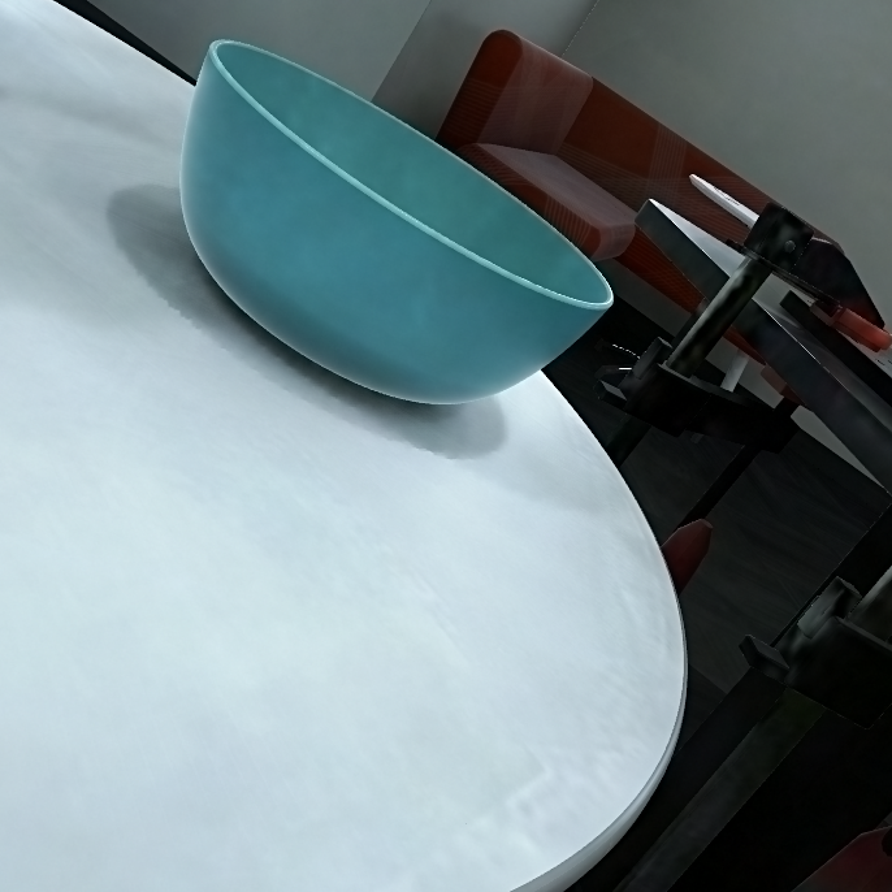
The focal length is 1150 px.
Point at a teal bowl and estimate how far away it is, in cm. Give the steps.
Position in the image: (304, 229)
Edge pixels: (184, 133), (549, 361)
Size in the image = √((549 - 184)² + (361 - 133)²) = 430 px
Actual size ≈ 14.3 cm
Distance = focal length · actual size / size in the image = 1150 · 14.3 / 430 = 38.2 cm
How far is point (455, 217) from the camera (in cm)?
49.9
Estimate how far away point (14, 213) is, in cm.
36.2
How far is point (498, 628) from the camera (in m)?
0.309
